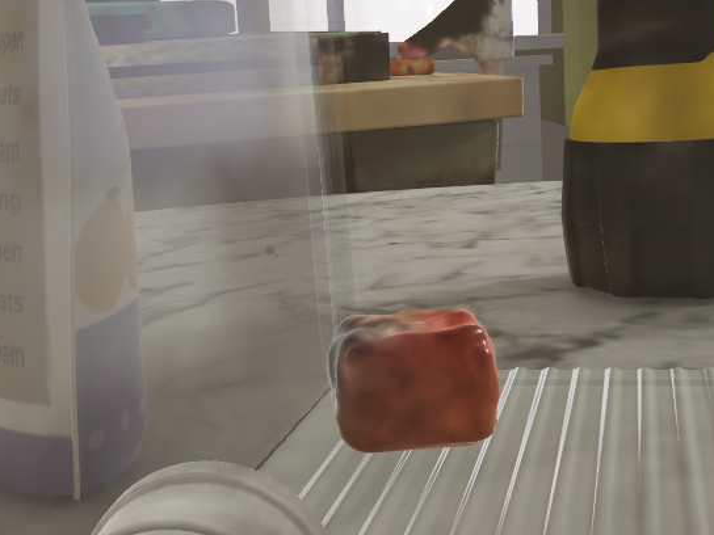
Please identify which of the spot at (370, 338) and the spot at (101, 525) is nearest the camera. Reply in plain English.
It's the spot at (101, 525).

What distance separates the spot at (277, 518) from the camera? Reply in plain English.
Estimated at 10.9 cm.

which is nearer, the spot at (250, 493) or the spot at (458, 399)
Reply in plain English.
Should be the spot at (250, 493).

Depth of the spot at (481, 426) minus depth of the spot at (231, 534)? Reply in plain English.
It's 8.5 cm deeper.

